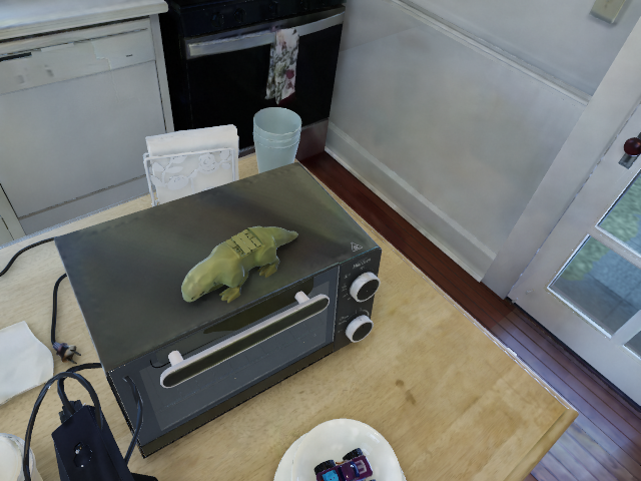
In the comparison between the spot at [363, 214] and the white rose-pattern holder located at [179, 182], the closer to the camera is the white rose-pattern holder located at [179, 182].
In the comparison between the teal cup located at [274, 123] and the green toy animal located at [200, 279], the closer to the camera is the green toy animal.
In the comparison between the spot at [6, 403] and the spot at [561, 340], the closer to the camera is the spot at [6, 403].
